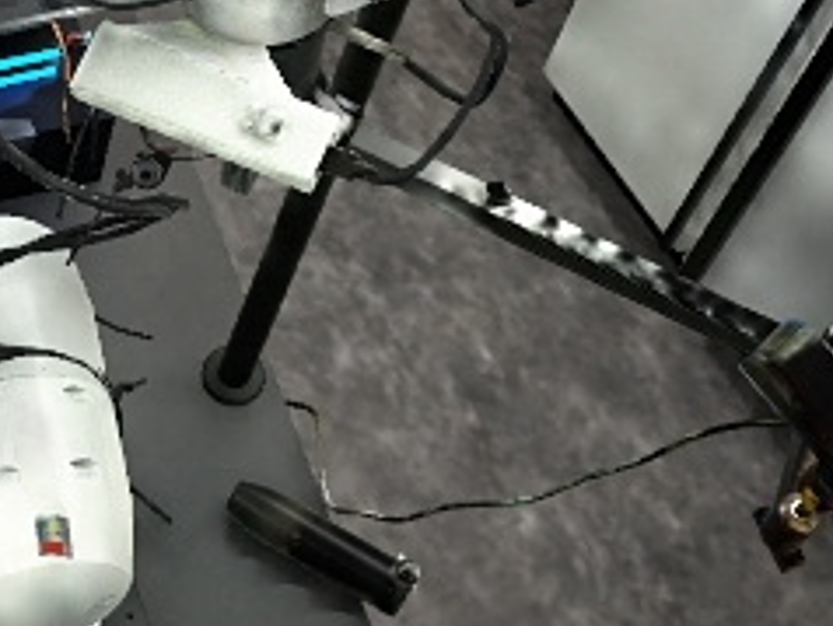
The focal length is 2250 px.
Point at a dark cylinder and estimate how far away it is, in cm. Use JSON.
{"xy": [386, 571], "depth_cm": 165.7}
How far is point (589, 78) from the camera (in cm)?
293.1
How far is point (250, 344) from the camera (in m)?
1.702
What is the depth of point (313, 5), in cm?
111.4
